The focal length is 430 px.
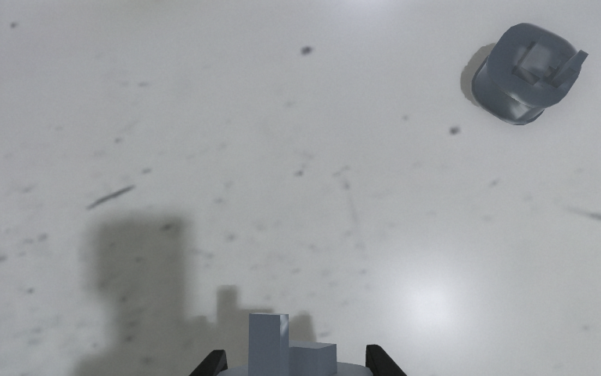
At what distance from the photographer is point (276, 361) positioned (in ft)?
0.278

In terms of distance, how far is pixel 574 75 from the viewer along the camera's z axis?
0.160m

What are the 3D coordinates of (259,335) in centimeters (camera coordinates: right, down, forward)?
(-0.8, 3.0, 8.8)

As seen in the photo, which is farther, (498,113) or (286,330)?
(498,113)

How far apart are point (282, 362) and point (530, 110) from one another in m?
0.137

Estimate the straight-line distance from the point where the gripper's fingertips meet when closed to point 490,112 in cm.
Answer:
13.1

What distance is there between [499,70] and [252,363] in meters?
0.138

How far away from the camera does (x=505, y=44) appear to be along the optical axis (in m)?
0.164

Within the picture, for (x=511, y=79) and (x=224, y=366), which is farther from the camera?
(x=511, y=79)

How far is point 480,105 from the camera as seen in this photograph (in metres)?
0.179

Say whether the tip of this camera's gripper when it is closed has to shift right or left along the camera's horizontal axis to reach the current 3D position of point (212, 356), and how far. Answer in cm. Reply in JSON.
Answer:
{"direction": "left", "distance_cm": 1.9}

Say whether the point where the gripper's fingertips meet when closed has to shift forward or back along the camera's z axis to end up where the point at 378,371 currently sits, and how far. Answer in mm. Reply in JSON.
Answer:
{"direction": "back", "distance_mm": 18}

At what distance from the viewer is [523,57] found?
16.3 cm

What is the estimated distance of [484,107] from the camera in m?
0.178

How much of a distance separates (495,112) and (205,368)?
5.84 inches

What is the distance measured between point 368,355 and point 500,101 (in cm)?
11.9

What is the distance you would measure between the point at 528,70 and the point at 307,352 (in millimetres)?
128

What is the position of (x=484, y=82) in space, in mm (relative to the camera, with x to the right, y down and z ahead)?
(72, -41, 170)

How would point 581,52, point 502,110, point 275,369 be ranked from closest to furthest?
point 275,369 → point 581,52 → point 502,110

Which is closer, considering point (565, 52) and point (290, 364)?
point (290, 364)

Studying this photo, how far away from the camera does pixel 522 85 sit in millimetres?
160

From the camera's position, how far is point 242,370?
0.321 ft

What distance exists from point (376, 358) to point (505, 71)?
0.121 meters

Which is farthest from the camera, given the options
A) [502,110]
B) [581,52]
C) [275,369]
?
[502,110]

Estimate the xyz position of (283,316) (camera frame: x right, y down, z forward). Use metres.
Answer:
(-0.003, 0.026, 0.087)

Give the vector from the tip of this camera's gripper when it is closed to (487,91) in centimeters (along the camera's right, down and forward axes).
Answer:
(7.4, -8.2, 6.5)

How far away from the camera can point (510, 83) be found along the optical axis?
6.33 inches
